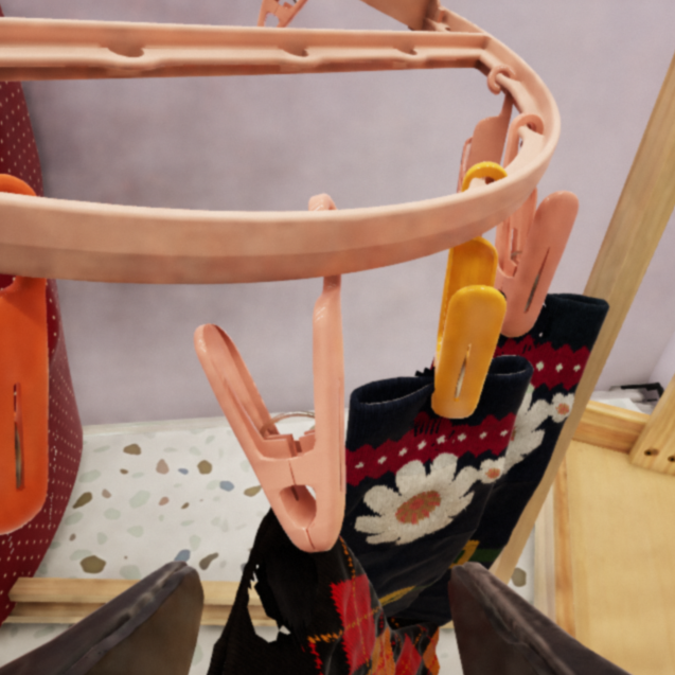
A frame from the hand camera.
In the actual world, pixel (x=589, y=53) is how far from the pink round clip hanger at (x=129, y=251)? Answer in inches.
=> 20 inches.
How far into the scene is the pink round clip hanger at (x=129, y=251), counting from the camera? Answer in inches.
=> 4 inches.
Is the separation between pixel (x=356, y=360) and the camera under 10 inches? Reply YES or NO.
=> NO.
